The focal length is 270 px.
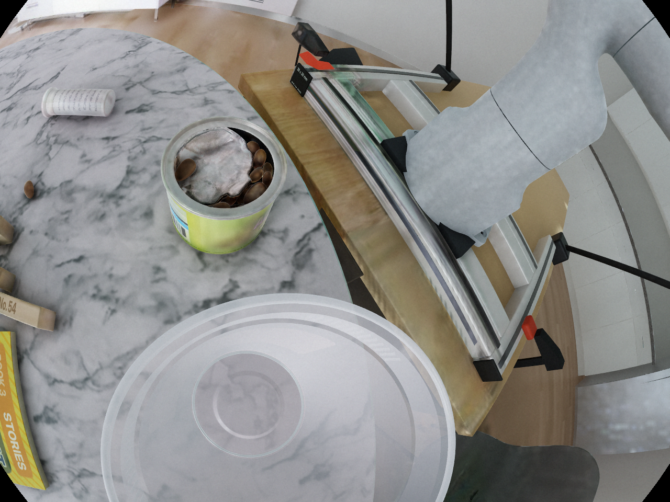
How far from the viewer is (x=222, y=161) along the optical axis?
0.180 meters

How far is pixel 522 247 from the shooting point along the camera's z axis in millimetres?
406

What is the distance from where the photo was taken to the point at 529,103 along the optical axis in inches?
6.83

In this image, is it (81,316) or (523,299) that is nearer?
(81,316)

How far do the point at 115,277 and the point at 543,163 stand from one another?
0.386m

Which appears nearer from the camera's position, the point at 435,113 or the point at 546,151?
the point at 546,151

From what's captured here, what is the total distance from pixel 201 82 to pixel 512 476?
45.96 inches

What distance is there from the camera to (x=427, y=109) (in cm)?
42.8

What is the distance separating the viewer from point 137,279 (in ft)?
0.552

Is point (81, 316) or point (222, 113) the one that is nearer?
point (81, 316)

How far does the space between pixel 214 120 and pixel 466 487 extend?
950mm

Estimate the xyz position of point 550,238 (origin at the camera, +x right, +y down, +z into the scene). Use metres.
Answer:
(0.502, -0.030, 0.497)

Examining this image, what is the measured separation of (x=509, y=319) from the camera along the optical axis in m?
0.335

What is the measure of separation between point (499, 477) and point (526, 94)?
38.17 inches

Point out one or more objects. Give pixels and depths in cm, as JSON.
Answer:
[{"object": "yellow green tin container", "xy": [195, 225], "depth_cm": 15.9}, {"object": "white tube", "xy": [85, 100], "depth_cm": 15.9}, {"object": "wooden block", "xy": [42, 318], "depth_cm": 10.7}]

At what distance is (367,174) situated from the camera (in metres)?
0.324

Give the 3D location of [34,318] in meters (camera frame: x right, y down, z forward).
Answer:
(-0.205, 0.046, 0.100)

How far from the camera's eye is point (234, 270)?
20.4 cm
